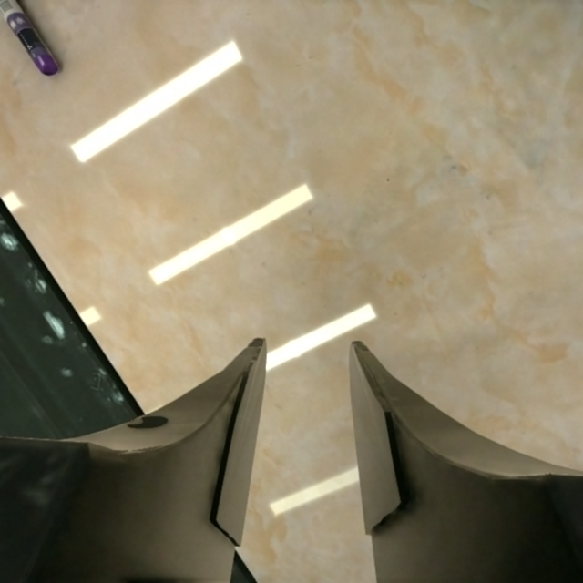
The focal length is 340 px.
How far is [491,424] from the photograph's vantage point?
0.783 ft

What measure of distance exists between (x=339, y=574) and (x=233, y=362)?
264 mm

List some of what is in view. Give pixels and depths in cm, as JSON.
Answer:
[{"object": "purple-tipped pen", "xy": [9, 12], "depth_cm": 18.9}]

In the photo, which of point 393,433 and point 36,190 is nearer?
point 393,433

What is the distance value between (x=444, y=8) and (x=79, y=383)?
329mm

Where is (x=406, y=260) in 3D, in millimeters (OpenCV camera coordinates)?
(74, -20, 218)

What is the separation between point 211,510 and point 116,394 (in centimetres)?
20.1

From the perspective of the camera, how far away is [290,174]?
8.29 inches

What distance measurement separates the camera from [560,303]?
21.9 cm

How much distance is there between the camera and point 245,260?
22.3 centimetres

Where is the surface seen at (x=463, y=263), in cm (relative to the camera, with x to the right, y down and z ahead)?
(10.9, -1.8, 21.7)

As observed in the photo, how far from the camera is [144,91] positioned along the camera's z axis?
0.205 metres

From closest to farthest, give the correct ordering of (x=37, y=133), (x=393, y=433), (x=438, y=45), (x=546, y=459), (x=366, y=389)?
(x=393, y=433) < (x=366, y=389) < (x=438, y=45) < (x=37, y=133) < (x=546, y=459)

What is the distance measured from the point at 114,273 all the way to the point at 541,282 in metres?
0.279

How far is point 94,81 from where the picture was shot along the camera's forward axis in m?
0.205

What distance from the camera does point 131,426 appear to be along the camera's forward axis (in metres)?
0.066

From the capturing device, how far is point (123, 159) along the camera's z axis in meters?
0.214

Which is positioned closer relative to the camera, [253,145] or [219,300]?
[253,145]
